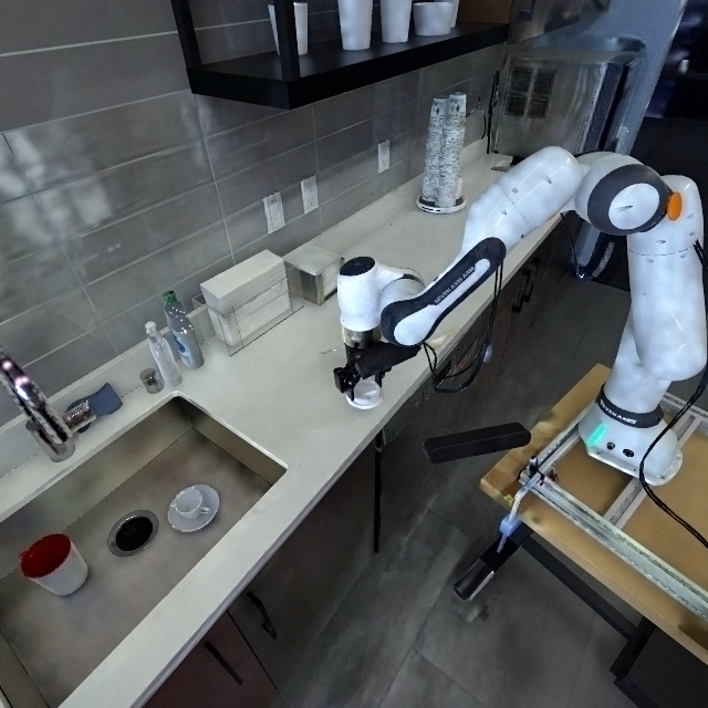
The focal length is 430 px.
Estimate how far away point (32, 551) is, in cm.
89.8
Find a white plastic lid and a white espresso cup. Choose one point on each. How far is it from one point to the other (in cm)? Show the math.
White plastic lid: at (370, 395), depth ≈ 104.4 cm
White espresso cup: at (193, 503), depth ≈ 107.2 cm
Gap across the image ≈ 51.3 cm
Depth gap = 107.2 − 104.4 = 2.8 cm
Straight-line distance = √(gap across the image² + depth gap²) = √(51.3² + 2.8²) = 51.4 cm
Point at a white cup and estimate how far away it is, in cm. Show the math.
Pixel: (426, 18)
Edge pixels: (413, 18), (453, 18)
Size in pixels = 453 − 413 = 40 px
Actual size ≈ 11.2 cm
Distance = focal length × actual size / size in pixels = 430 × 11.2 / 40 = 120.4 cm
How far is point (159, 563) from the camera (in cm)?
97.6
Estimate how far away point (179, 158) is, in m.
1.022
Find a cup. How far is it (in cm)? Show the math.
Pixel: (48, 565)
Edge pixels: (36, 541), (70, 592)
Size in pixels = √((70 − 36)² + (592 − 541)²) = 61 px
Actual size ≈ 13.3 cm
Distance = focal length × actual size / size in pixels = 430 × 13.3 / 61 = 93.8 cm
